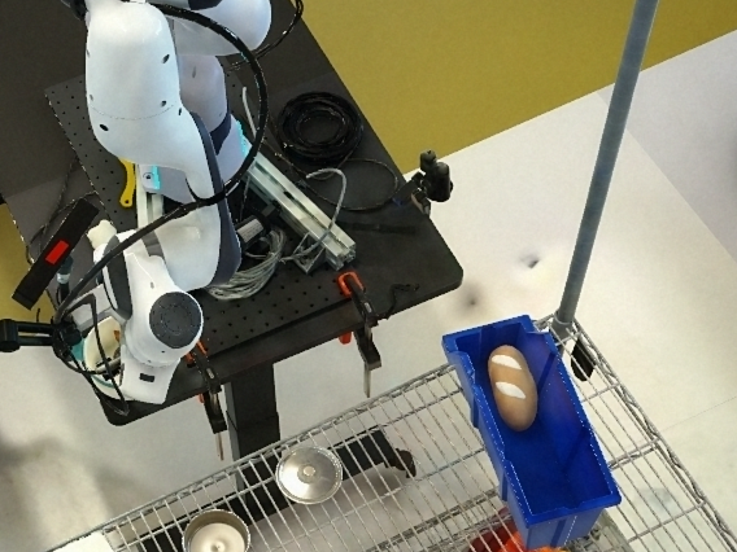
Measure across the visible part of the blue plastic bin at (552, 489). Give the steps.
Real size ≈ 35.6 cm
Opposite edges: (486, 324), (578, 537)
Size in pixels = √((578 − 486)² + (537 − 324)²) = 232 px
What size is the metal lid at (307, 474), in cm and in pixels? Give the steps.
Real size ≈ 9.9 cm
Opposite edges: (275, 474), (342, 474)
Size in pixels = 342 − 275 = 67 px
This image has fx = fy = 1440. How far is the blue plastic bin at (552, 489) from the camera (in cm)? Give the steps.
Depth = focal length × real size ÷ size in pixels = 1440 × 35.6 ÷ 232 = 221.0 cm
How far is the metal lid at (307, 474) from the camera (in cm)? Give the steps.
Depth = focal length × real size ÷ size in pixels = 1440 × 9.9 ÷ 67 = 212.8 cm
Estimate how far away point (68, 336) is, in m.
2.11
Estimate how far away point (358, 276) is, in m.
2.24
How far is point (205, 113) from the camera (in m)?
2.10
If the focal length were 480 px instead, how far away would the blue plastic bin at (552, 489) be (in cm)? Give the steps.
Depth = focal length × real size ÷ size in pixels = 480 × 35.6 ÷ 232 = 73.7 cm
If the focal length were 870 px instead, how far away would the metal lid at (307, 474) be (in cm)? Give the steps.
Depth = focal length × real size ÷ size in pixels = 870 × 9.9 ÷ 67 = 128.6 cm
